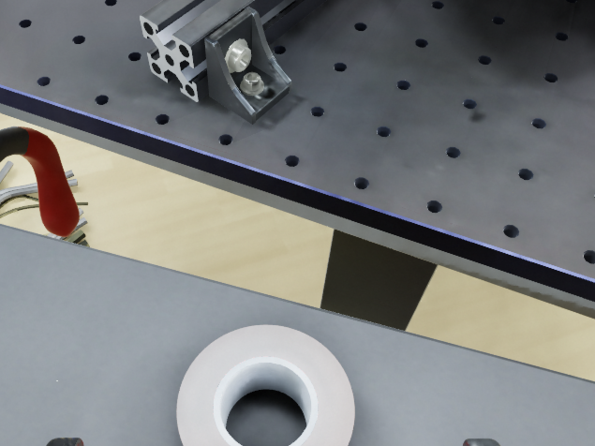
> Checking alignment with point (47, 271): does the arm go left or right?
left
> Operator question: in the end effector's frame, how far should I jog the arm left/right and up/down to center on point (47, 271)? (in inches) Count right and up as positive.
-3.3, 0.6
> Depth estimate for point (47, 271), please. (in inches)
8.8
